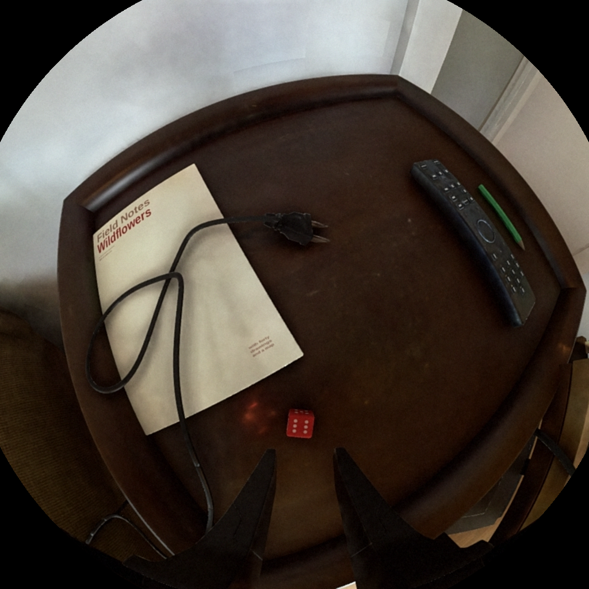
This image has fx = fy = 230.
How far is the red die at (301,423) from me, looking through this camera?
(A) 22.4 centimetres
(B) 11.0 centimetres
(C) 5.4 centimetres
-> (B)
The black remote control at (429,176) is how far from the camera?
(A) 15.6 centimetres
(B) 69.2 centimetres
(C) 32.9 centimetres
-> (A)
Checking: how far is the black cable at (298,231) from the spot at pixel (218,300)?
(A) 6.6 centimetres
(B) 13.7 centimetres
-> (A)
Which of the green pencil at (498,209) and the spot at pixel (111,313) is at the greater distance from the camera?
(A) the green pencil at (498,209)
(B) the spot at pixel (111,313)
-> (A)
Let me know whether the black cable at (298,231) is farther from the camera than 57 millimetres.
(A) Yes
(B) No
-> (A)
